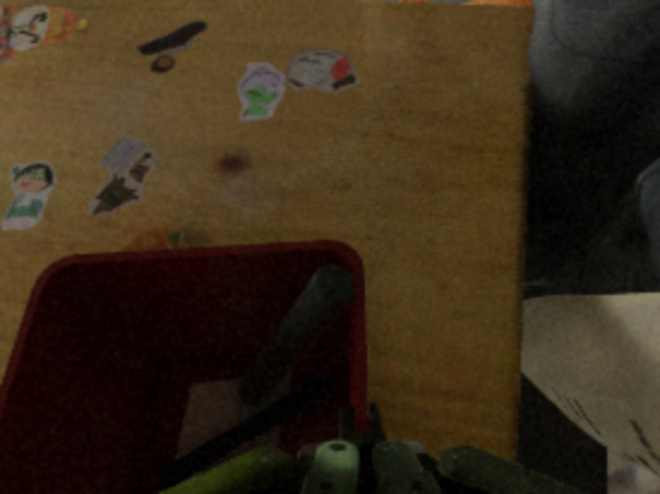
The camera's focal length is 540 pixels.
Prompt: how far between the point at (13, 404) and the dark grey marker at (265, 370)
Round it.
Response: about 9 centimeters

Prompt: I wonder if the point at (214, 8) is further away from the camera than the point at (70, 267). True or false?
Response: true

Prompt: From where the camera stands, is the dark grey marker at (265, 370) or the point at (591, 404) closer?
Response: the dark grey marker at (265, 370)

Prompt: Distance between the point at (174, 447) and the point at (591, 404) please
Round it.
Response: about 29 centimeters

